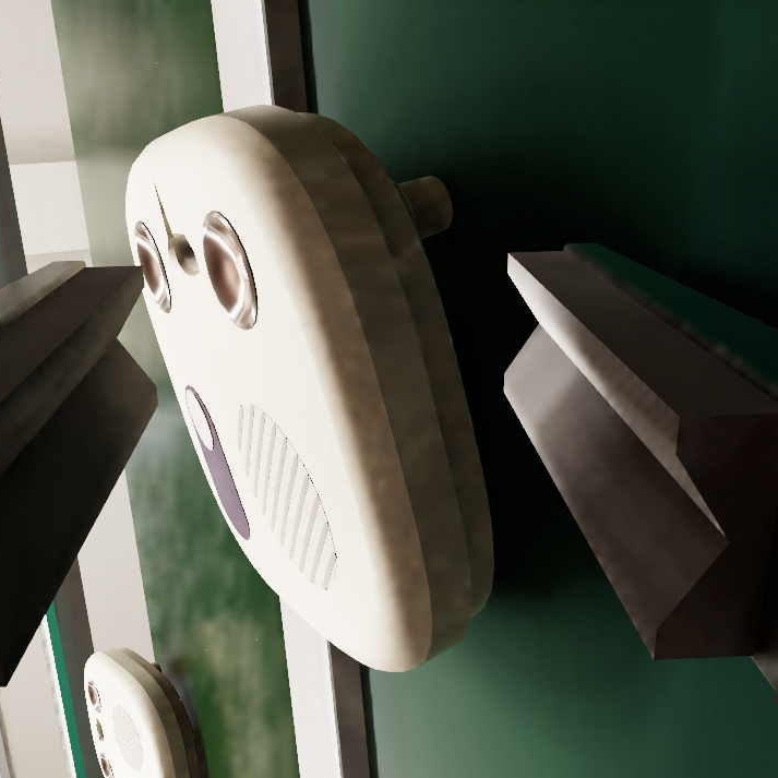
side offset from the jaws to the spot at column 349, row 620 (centimetres; positive means right) = 0.3
the spot at column 115, row 686 lateral side vs the fingertips = left
gripper move toward the spot at column 319, row 302 (centimetres; use signs: + is right and up and forward) = (-0.1, 0.1, 0.6)
